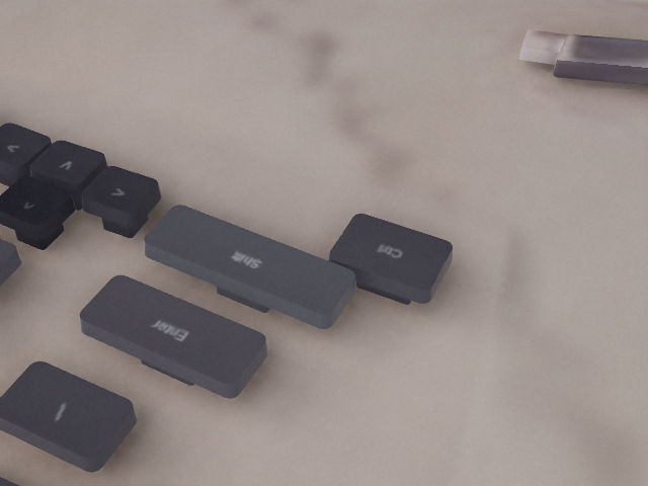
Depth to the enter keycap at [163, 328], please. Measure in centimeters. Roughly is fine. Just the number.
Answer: 21
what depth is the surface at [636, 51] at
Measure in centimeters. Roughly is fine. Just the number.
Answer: 29
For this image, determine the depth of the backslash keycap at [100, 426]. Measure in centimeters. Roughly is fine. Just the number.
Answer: 19
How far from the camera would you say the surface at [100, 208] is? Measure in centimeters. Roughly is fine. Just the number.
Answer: 24
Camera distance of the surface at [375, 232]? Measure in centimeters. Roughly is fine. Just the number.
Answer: 23
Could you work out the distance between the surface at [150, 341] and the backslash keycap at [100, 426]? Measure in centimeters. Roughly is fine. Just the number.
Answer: 2
